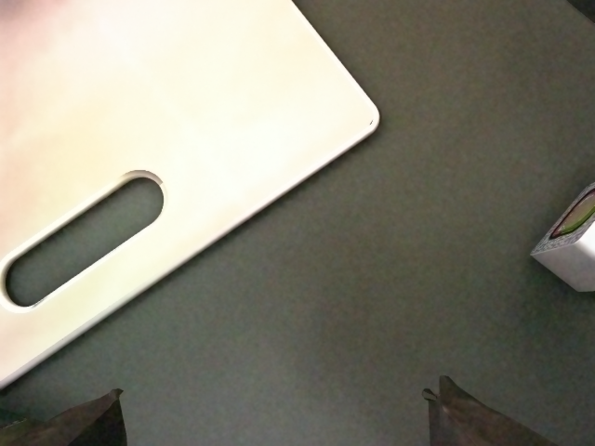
Question: Am I, at my fingertips, closer than 21 cm to point (218, 216)?
Answer: yes

Question: Please report the left/right offset of point (206, 425) from the gripper.
Answer: 3.2 cm to the left

Question: What horizontal-and-vertical displacement aligns the gripper with point (38, 27)?
Answer: 12.0 cm to the left, 6.7 cm up

Question: Would the hand remain short of point (206, 425) following a 3 cm forward move along its axis?
Answer: yes

Question: fingertips to point (38, 27), forward component along the gripper's axis only?
Answer: 16.7 cm

